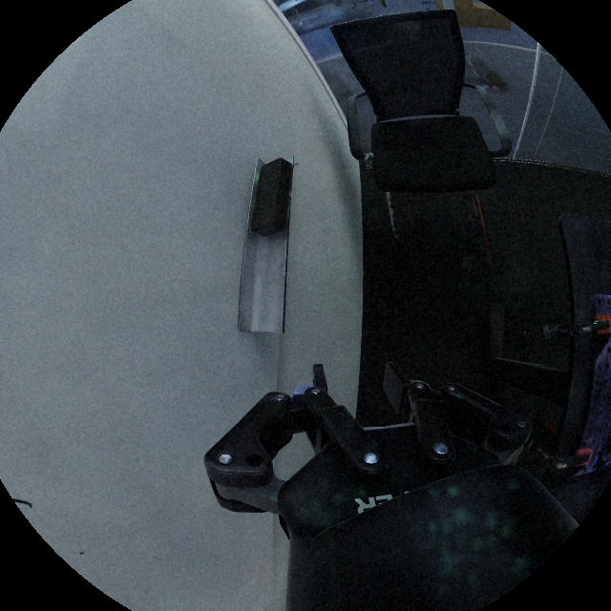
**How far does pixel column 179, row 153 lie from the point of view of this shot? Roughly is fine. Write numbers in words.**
nine inches

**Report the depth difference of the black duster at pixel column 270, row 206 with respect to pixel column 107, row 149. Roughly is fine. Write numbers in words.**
seven inches

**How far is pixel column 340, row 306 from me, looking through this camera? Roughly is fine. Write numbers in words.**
thirty-two inches

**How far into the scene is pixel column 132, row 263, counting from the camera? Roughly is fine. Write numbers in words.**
seven inches

